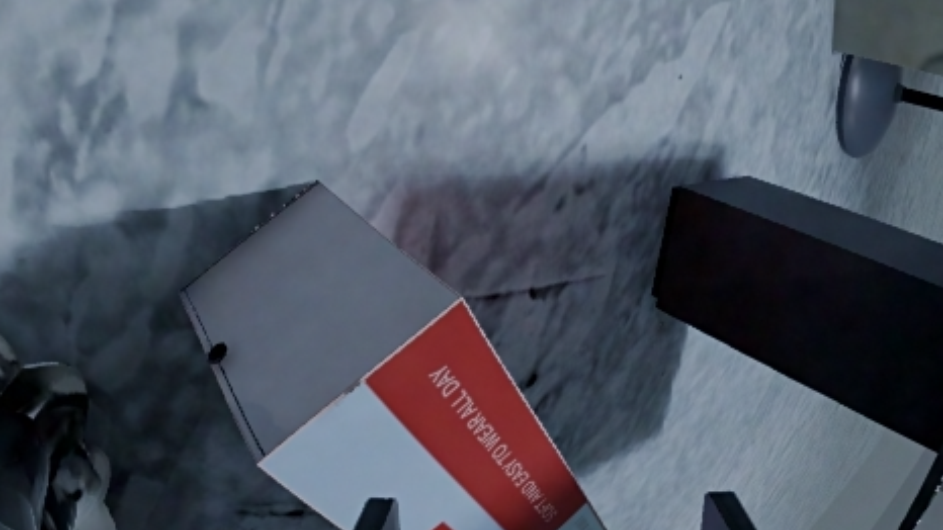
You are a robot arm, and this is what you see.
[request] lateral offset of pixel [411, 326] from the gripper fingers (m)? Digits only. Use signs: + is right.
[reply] -0.05
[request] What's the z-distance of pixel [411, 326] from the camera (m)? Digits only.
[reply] 0.26
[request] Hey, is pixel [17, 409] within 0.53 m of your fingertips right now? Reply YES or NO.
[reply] YES
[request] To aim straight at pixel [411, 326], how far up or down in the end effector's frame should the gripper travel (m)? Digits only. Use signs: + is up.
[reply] +0.02
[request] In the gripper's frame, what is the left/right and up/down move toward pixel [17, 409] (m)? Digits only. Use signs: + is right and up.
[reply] [-0.27, -0.03]
